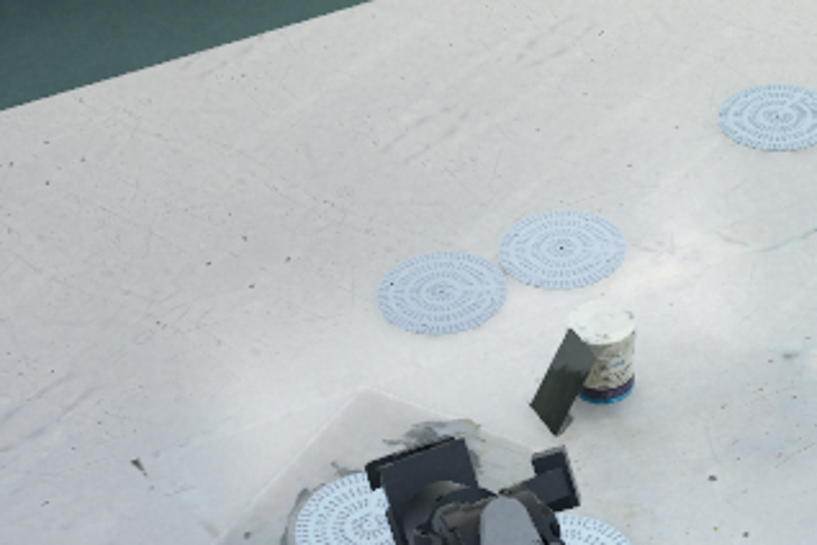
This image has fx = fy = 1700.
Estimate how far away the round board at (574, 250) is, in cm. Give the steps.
Actual size ≈ 12.7 cm
Edges: (498, 250), (626, 250)
Size in the image = 626 - 498 = 128 px
Depth = focal length × actual size / size in the image = 1700 × 12.7 / 128 = 168.7 cm
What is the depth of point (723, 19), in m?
1.988
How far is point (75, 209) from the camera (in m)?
1.811
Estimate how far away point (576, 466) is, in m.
1.462
